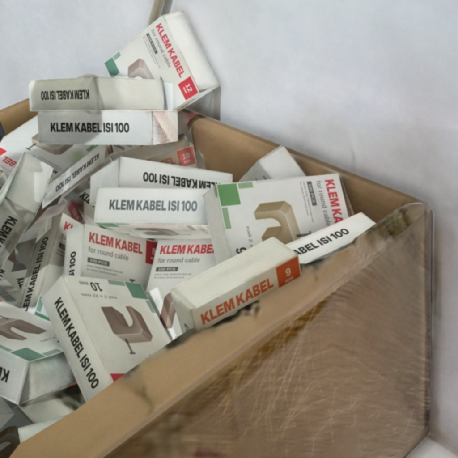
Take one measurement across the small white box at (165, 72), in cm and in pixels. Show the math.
Real size ≈ 6.8 cm
Opposite edges: (140, 33), (187, 106)
Size in pixels = √((187 - 140)² + (106 - 33)²) = 87 px
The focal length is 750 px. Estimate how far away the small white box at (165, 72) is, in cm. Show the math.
Depth = focal length × real size / size in pixels = 750 × 6.8 / 87 = 58.6 cm
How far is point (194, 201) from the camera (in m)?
0.495
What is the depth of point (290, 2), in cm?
48.4
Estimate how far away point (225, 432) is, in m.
0.393
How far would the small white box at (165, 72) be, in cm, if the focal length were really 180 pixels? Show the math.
Depth = focal length × real size / size in pixels = 180 × 6.8 / 87 = 14.1 cm
